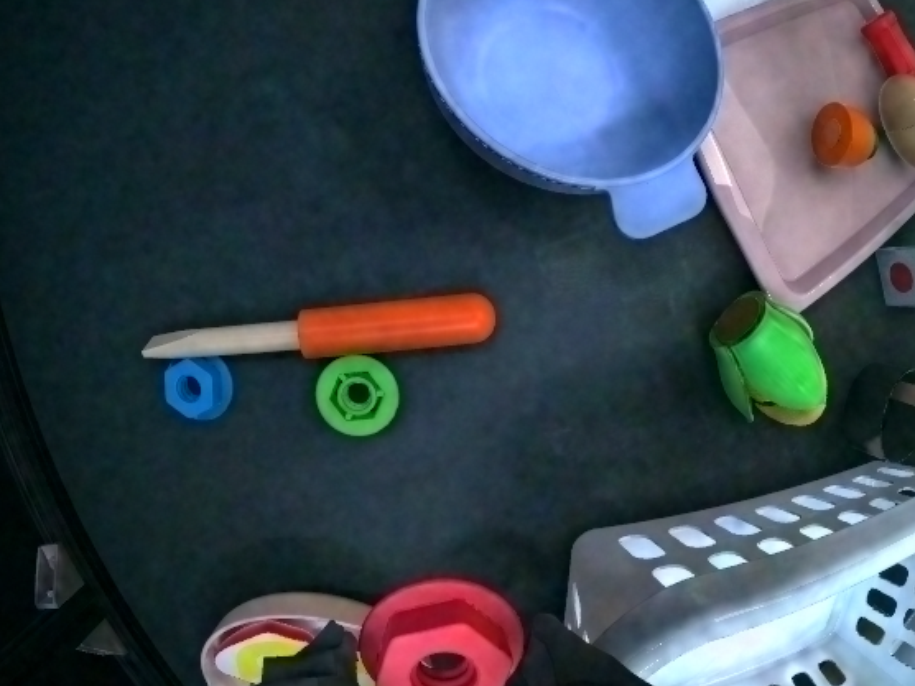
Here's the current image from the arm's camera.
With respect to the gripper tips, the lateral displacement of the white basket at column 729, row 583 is nine centimetres to the right.
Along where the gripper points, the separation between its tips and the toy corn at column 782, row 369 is nine centimetres.
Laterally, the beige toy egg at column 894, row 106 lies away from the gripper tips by twenty-seven centimetres to the right.
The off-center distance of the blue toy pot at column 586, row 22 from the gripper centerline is seven centimetres to the right.
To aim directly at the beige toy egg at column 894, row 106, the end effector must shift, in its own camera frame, up.
